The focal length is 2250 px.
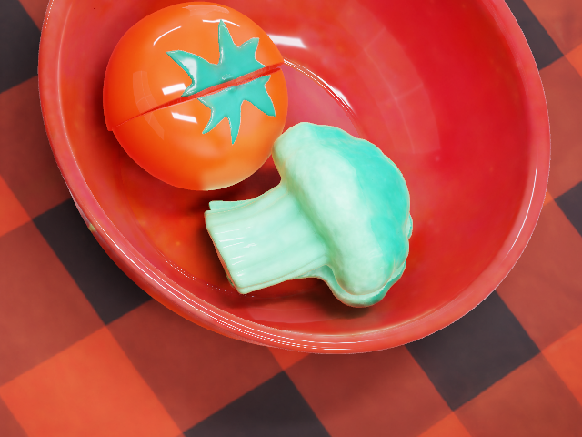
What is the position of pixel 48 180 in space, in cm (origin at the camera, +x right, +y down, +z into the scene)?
(-7.5, -1.2, 69.8)

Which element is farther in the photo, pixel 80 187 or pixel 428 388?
pixel 428 388

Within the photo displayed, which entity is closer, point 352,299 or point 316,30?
point 352,299

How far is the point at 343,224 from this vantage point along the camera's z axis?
0.668 meters

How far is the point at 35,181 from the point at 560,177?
0.598 feet

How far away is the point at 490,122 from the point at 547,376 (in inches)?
3.35

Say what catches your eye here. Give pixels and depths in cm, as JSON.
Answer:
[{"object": "toy tomato", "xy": [207, 79], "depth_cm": 67.4}, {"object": "green toy broccoli", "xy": [335, 188], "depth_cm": 66.8}]

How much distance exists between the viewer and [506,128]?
70.9cm

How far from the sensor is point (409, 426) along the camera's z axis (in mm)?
705

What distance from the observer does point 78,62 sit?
692mm

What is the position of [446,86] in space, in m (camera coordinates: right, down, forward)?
(0.050, -0.043, 0.729)

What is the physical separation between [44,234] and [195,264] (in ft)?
0.157

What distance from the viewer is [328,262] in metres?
0.683

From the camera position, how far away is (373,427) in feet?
2.300

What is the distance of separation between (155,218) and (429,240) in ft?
0.287

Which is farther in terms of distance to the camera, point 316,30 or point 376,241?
point 316,30

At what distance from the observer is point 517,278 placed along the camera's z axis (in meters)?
0.740

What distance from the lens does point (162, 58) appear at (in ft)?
2.206
